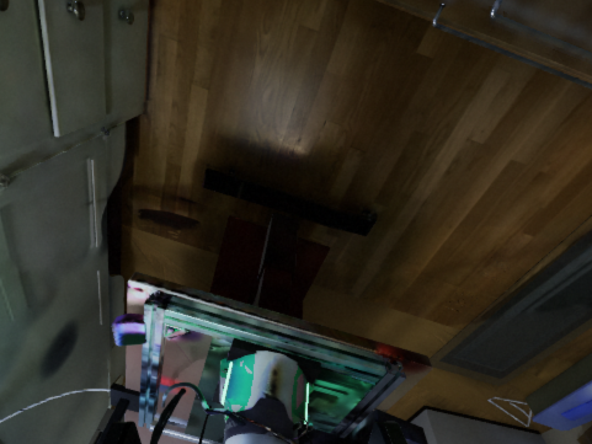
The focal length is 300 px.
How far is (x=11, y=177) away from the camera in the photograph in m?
0.52

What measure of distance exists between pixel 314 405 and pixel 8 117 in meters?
0.80

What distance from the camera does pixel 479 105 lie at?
42.58 inches

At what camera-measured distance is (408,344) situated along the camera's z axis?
158.5 cm

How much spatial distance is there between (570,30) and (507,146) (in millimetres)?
654

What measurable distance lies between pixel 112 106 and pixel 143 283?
0.59 meters

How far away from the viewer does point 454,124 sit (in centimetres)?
110.5

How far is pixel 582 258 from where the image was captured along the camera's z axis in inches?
52.69

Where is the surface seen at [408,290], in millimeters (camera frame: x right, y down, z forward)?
(483, 329, 1419)

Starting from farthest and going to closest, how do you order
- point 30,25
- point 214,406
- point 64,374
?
point 64,374
point 214,406
point 30,25

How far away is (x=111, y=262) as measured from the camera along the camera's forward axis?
1.33 metres

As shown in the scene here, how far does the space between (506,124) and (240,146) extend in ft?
2.77

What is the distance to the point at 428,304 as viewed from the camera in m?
1.45

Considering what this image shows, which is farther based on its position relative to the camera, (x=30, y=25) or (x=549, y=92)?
(x=549, y=92)

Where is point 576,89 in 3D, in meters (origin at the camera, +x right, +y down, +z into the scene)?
(0.778, -0.354, 1.069)

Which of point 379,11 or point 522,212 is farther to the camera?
point 522,212

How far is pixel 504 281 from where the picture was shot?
1391 millimetres
